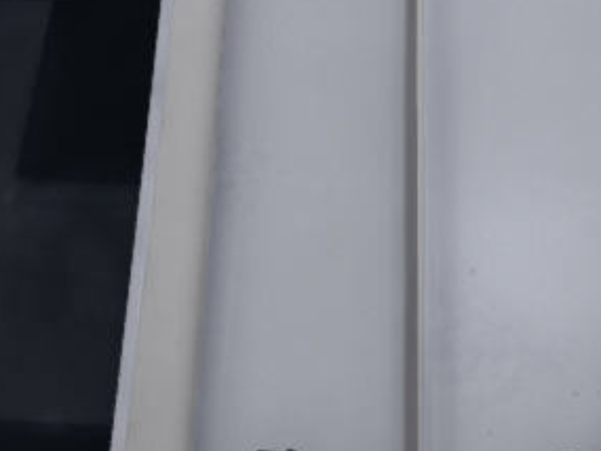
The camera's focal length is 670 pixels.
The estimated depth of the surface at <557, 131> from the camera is 16 centimetres.
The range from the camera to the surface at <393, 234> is 17 centimetres.
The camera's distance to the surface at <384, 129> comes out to 17 centimetres.
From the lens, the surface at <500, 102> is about 17 centimetres away.
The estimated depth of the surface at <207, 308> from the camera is 17 centimetres.
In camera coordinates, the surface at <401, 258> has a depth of 16 centimetres.
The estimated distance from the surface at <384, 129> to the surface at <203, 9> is 5 centimetres.
